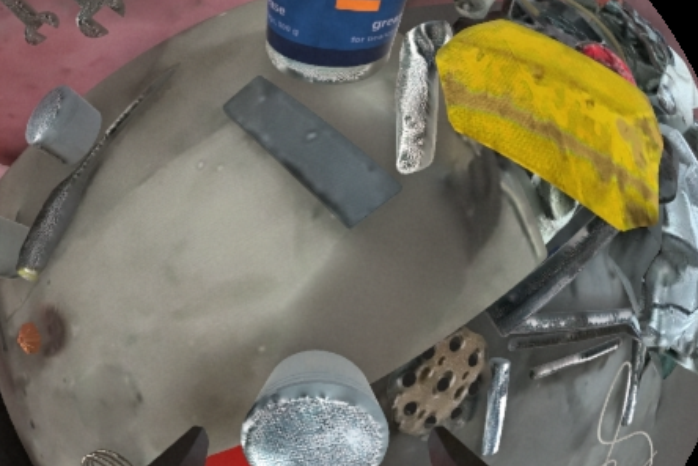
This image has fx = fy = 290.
Query: Tell me how to nudge the arm so it's aiming right at the yellow container @ x=602, y=158. Measure in inches. Round it. Digits only. Positive means right and down.
Result: (6, -5)
Query: Which direction along the image's vertical axis must the gripper shift to point at the crumpled silver tube @ x=415, y=120?
Result: up
Query: In the image from the wrist camera, what shift lines the gripper up on the dark screwdriver @ x=41, y=252 (inches)? Round it. Digits only. Count right and down as positive.
Result: (-9, -2)
Query: Give me the in-plane correction for aiming the gripper at the surface at x=51, y=222. Measure in inches. Round it. Digits only. Count right and down as positive.
Result: (-8, -3)
